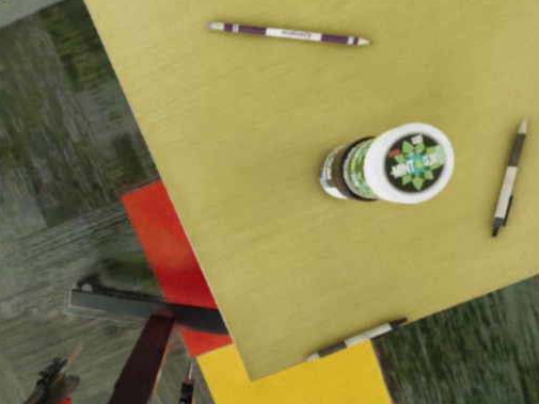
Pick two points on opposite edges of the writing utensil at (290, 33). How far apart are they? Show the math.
Physical span ≈ 18.9 cm
Opposite edges: (207, 25), (373, 42)
Span in pixels = √((373 − 207)² + (42 − 25)²) = 167 px
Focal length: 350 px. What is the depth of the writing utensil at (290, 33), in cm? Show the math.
Depth = focal length × physical span ÷ span in pixels = 350 × 18.9 ÷ 167 = 39.6 cm
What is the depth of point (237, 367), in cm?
127.9
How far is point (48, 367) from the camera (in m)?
0.503
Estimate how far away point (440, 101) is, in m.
0.416
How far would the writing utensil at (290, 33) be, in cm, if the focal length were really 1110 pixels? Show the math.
Depth = focal length × physical span ÷ span in pixels = 1110 × 18.9 ÷ 167 = 125.6 cm
